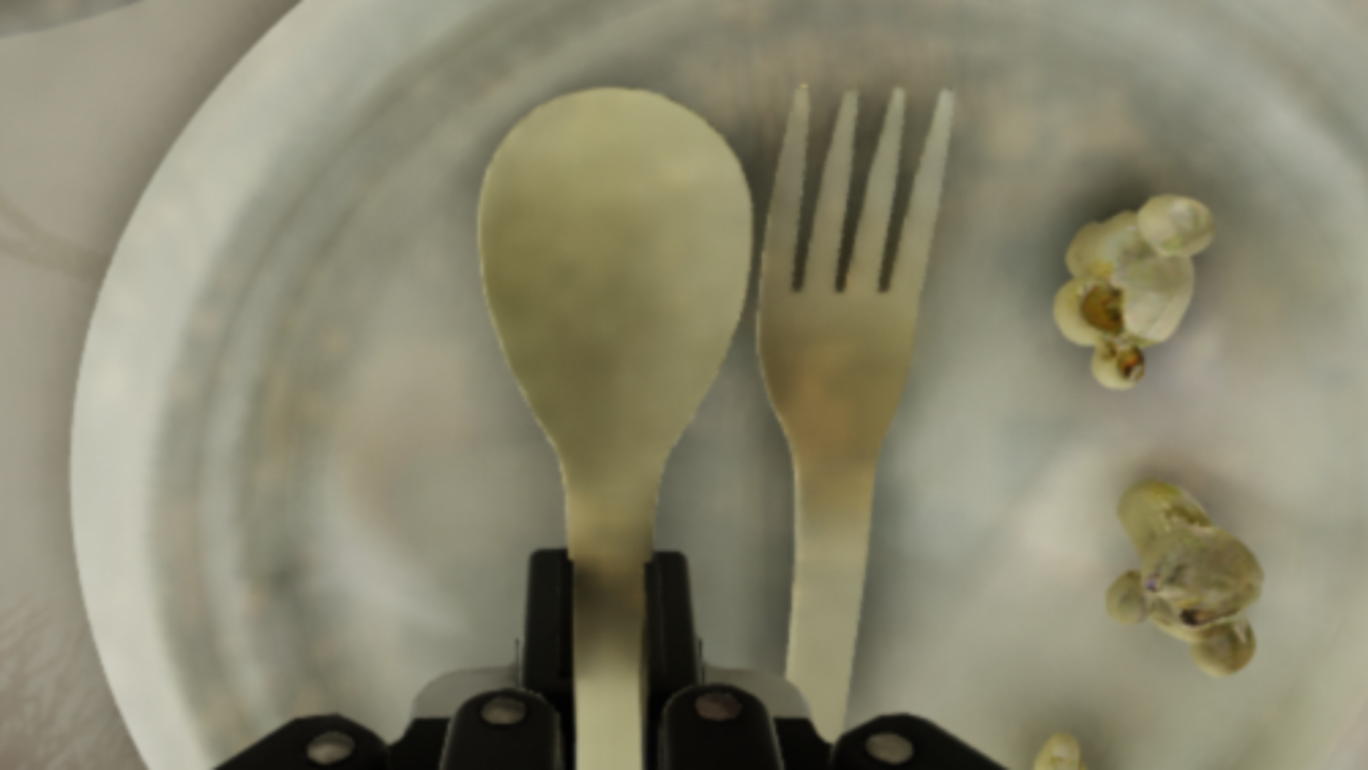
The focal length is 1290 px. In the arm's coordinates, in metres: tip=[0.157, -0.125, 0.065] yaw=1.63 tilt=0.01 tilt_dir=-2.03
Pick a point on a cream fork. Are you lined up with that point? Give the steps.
Cream fork: at (847, 391)
Going straight down, the gripper lands at: (612, 530)
Error right in the picture ≈ 0.035 m
Error up in the picture ≈ 0.026 m
Picture right, in the arm's axes = (cos(yaw), sin(yaw)) = (cos(1.63), sin(1.63)) = (-0.059, 0.998)
Picture up, in the arm's axes = (-sin(yaw), cos(yaw)) = (-0.998, -0.059)
Move = error right · picture right + error up · picture up = 0.035 · (-0.059, 0.998) + 0.026 · (-0.998, -0.059) = (-0.028, 0.033) m
New position = tip + move = (0.157, -0.125) + (-0.028, 0.033) = (0.129, -0.092) m
Distance to move = √((-0.028)² + 0.033²) = 0.043 m
Lined up (within 0.02 m)? 0.043 ≥ 0.02, so no
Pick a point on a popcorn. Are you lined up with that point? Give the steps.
Popcorn: at (1109, 296)
Going straight down, the gripper lands at: (612, 530)
Error right in the picture ≈ 0.070 m
Error up in the picture ≈ 0.043 m
Picture right, in the arm's axes = (cos(yaw), sin(yaw)) = (cos(1.63), sin(1.63)) = (-0.059, 0.998)
Picture up, in the arm's axes = (-sin(yaw), cos(yaw)) = (-0.998, -0.059)
Move = error right · picture right + error up · picture up = 0.070 · (-0.059, 0.998) + 0.043 · (-0.998, -0.059) = (-0.047, 0.067) m
New position = tip + move = (0.157, -0.125) + (-0.047, 0.067) = (0.110, -0.058) m
Distance to move = √((-0.047)² + 0.067²) = 0.082 m
Lined up (within 0.02 m)? 0.082 ≥ 0.02, so no
